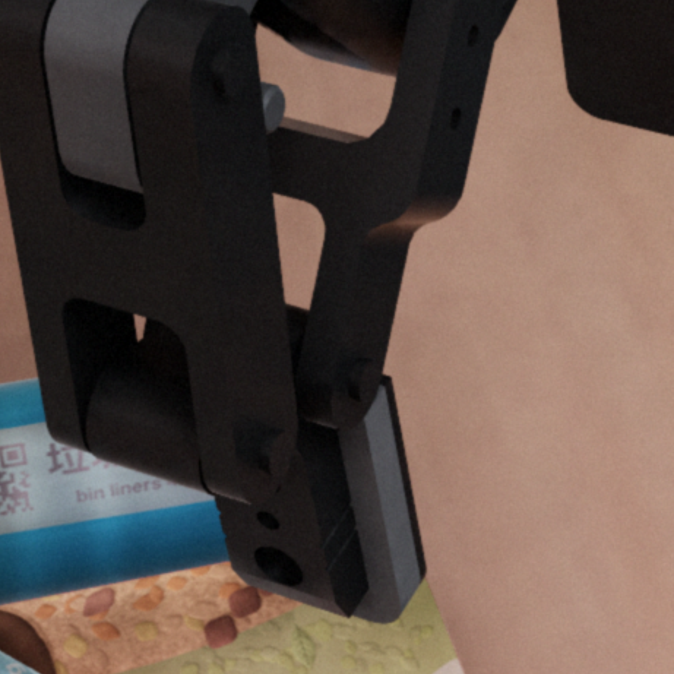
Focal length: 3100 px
> Find the distance between the surface at x=510, y=398 and the camera. Give it in mm. Reply in plain English.
Roughly 656 mm.
> I want to know how far the surface at x=505, y=189 is from the camera. Give it in mm. Reply in plain English.
694 mm.
> How far is the surface at x=171, y=218 located from the surface at x=505, y=189, in mm? Reply in plain English.
That's roughly 398 mm.
